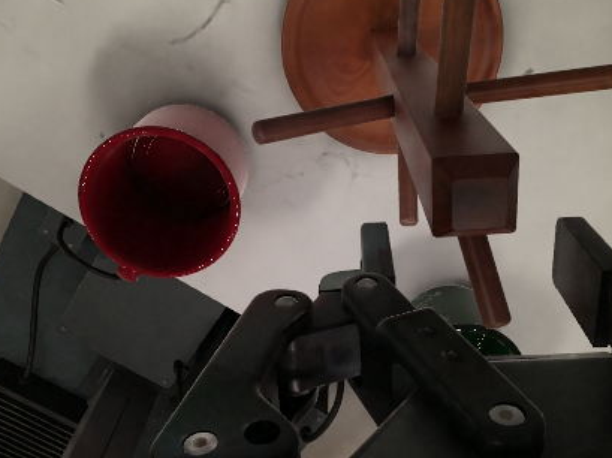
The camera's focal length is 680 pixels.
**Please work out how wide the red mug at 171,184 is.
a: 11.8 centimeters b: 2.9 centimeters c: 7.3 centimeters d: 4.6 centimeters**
a

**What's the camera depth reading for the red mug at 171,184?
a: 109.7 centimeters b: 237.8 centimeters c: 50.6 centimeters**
c

